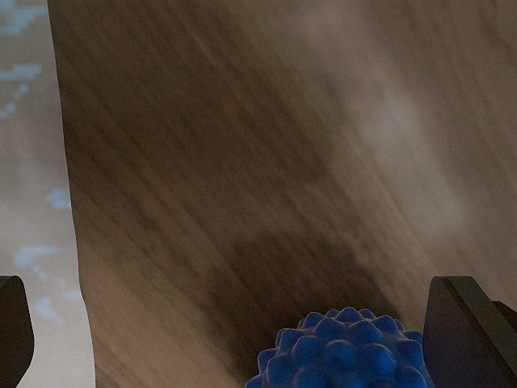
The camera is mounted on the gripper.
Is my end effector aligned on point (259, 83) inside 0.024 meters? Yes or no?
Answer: No
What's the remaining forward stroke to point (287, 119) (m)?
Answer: 0.049 meters
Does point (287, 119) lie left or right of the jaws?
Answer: Right
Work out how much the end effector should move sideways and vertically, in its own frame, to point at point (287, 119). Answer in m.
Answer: Right by 0.015 meters and up by 0.030 meters
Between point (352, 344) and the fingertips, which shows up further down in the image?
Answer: Point (352, 344)
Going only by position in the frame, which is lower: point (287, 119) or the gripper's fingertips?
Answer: The gripper's fingertips
